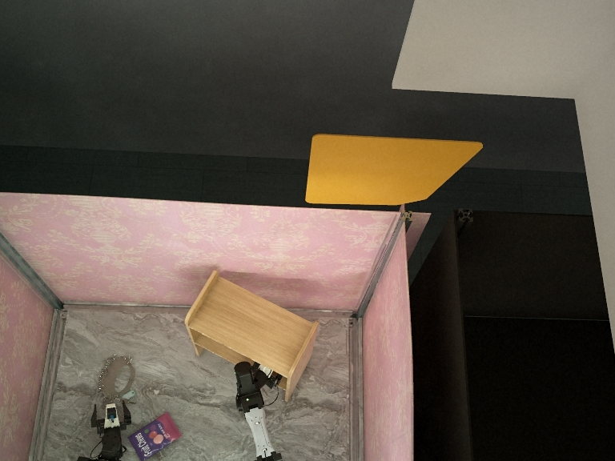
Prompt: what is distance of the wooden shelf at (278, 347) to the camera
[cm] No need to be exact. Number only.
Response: 234

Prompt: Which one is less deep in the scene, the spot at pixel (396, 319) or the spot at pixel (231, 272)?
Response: spot at pixel (396, 319)

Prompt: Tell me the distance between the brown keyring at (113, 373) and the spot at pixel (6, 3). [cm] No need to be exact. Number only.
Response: 155

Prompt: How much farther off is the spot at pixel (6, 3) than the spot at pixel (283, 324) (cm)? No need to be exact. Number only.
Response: 51

